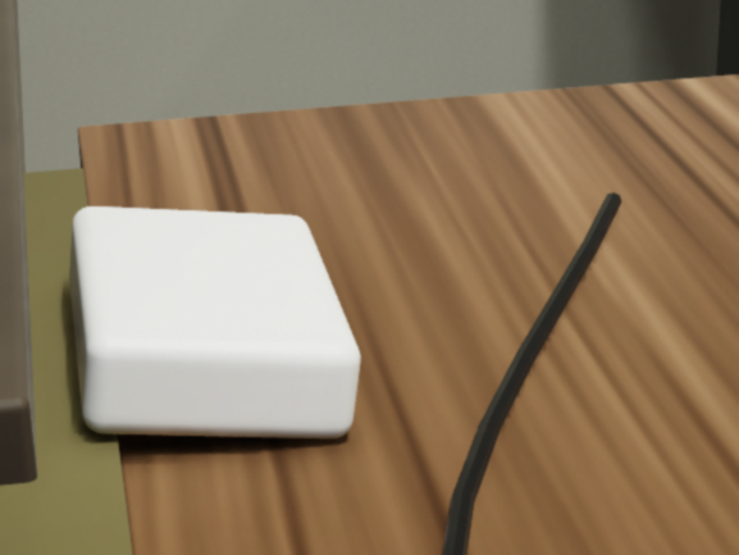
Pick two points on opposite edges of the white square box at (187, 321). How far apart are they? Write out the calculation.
Physical span: about 5.1 cm
Opposite edges: (73, 319), (349, 325)
Span in pixels = sqrt((349 - 73)^2 + (325 - 319)^2) = 276 px
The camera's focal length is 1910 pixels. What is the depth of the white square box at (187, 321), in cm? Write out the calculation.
Depth = focal length * physical span / span in pixels = 1910 * 5.1 / 276 = 35.3 cm
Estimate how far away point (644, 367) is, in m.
0.380
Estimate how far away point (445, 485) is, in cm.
33.9
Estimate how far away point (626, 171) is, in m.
0.480
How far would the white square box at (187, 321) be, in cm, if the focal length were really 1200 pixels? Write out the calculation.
Depth = focal length * physical span / span in pixels = 1200 * 5.1 / 276 = 22.2 cm
